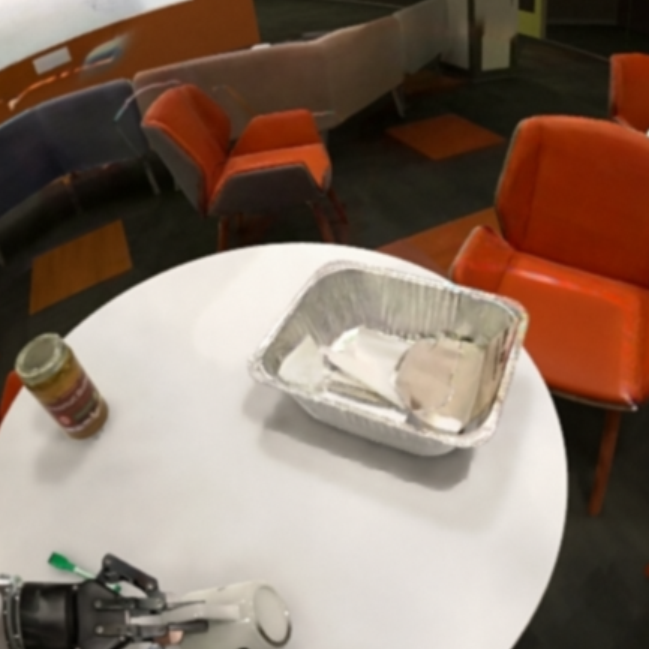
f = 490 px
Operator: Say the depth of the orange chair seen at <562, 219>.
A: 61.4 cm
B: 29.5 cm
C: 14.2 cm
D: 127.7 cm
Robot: D
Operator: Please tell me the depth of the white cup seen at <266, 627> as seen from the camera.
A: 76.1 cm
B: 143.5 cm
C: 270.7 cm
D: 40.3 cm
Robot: D
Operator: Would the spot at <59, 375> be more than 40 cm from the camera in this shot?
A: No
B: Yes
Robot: B
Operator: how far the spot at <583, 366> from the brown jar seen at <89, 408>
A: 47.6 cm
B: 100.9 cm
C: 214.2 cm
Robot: B
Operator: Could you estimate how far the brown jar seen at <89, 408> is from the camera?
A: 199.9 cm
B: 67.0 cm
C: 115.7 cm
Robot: B
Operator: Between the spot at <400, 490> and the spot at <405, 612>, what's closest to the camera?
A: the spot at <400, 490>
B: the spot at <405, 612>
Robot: B
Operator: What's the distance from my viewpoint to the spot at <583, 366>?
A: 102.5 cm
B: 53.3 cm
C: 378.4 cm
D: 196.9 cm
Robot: A
